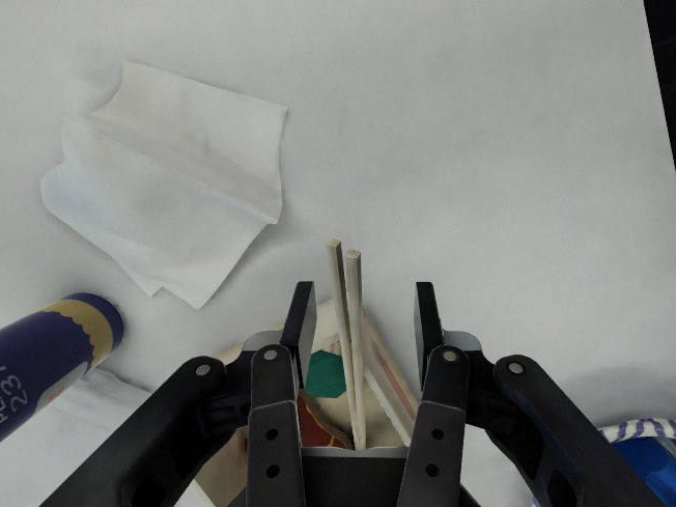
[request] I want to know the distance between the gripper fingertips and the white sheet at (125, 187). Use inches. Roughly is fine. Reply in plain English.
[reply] From the fingertips, the distance to the white sheet at (125, 187) comes to 6 in.
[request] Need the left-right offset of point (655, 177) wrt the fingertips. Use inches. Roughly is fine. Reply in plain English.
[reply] Centering the tool tip on point (655, 177) calls for a sideways translation of 7 in right.
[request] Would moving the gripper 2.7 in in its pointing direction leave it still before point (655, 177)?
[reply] yep
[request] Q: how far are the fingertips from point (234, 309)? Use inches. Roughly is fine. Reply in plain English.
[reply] From the fingertips, the distance to point (234, 309) comes to 6 in.
